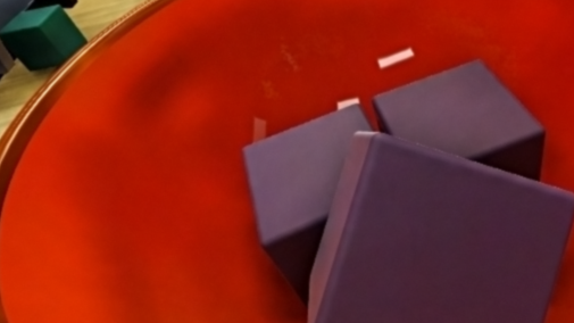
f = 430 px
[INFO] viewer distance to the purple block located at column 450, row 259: 4 centimetres
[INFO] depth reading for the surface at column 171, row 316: 7 centimetres
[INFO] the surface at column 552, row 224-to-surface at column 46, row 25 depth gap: 23 centimetres
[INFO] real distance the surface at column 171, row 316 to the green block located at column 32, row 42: 25 centimetres
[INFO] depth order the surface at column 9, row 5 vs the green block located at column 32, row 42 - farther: The surface at column 9, row 5
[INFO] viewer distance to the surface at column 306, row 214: 7 centimetres
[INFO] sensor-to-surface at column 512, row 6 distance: 9 centimetres
